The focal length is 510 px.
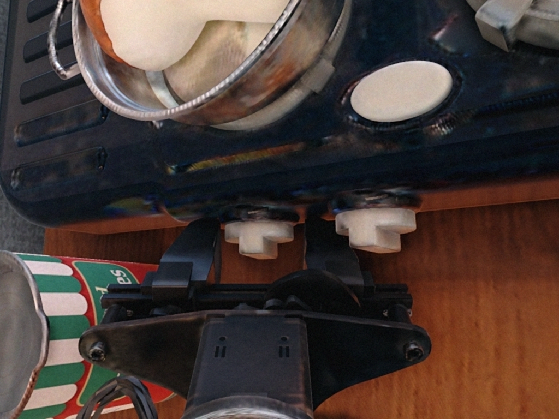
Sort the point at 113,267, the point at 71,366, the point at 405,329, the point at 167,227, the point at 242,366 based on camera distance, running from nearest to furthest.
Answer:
the point at 242,366 → the point at 405,329 → the point at 71,366 → the point at 113,267 → the point at 167,227

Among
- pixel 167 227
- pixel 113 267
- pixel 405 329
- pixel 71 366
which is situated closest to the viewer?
pixel 405 329

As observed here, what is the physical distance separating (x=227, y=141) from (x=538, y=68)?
101mm

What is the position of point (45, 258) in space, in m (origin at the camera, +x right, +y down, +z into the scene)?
(-0.089, 0.019, 0.196)

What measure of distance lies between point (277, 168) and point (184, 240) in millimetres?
43

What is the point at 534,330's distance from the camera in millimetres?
165

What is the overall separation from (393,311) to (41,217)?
0.179m

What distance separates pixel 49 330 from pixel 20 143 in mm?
131

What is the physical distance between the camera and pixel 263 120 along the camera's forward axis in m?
0.171

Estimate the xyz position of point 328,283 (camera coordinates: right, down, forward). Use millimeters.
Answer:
(14, 22, 150)

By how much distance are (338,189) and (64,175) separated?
0.454 ft

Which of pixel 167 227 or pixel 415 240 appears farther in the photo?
pixel 167 227

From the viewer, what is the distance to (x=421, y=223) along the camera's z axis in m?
0.190

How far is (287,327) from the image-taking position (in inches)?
5.49

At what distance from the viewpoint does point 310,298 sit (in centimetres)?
15.2

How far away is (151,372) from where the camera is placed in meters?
0.152

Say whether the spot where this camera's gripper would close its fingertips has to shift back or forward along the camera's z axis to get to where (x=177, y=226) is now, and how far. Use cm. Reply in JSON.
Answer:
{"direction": "forward", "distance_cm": 4.6}

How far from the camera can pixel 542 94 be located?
0.425 ft

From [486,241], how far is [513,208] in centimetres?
1.4

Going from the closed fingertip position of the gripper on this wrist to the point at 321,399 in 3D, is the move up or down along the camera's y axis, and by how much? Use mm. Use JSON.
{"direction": "down", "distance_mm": 44}

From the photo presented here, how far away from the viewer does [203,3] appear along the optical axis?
15.2 cm

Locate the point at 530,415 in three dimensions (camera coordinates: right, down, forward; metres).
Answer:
(0.079, 0.065, 0.162)

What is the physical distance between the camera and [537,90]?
0.428 ft

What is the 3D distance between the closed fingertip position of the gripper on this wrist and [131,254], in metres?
0.097

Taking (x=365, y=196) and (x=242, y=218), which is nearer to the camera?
(x=365, y=196)

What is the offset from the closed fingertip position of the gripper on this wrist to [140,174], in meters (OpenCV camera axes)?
(-0.051, -0.028, 0.004)

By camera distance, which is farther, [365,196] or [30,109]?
[30,109]
